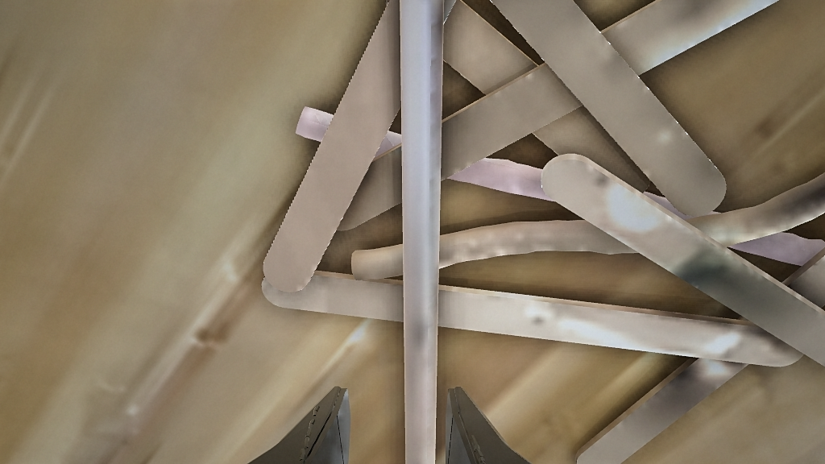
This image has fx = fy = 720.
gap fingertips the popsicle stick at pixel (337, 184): 4.0 cm.
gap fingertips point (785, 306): 7.6 cm.
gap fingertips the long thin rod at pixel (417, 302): 1.6 cm.
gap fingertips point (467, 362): 2.9 cm.
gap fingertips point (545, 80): 6.3 cm.
